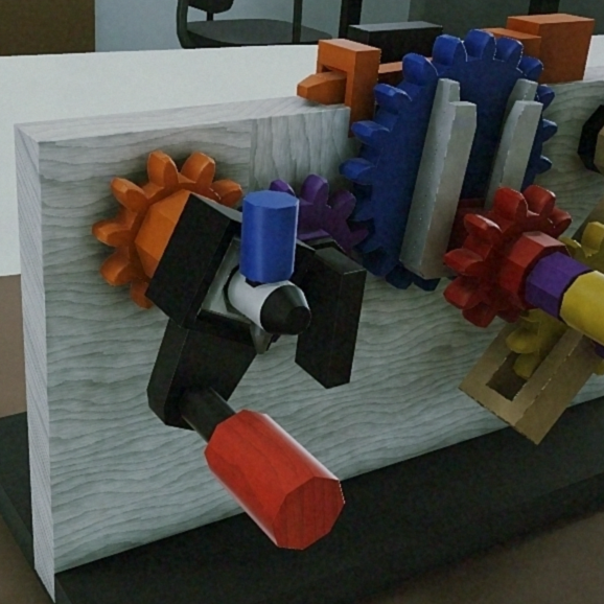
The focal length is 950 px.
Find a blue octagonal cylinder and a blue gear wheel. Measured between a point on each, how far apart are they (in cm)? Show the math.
Blue octagonal cylinder: at (265, 251), depth ≈ 27.0 cm
Blue gear wheel: at (411, 162), depth ≈ 36.6 cm
Difference across the image ≈ 7.4 cm
Depth difference = 36.6 − 27.0 = 9.6 cm
Total distance = √(difference across the image² + depth difference²) = √(7.4² + 9.6²) = 12.1 cm
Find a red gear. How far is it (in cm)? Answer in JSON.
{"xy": [483, 287], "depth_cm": 35.6}
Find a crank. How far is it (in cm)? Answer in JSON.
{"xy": [292, 494], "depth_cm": 24.4}
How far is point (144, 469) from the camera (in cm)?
38.0
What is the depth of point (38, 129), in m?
0.318
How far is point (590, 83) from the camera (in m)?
0.418
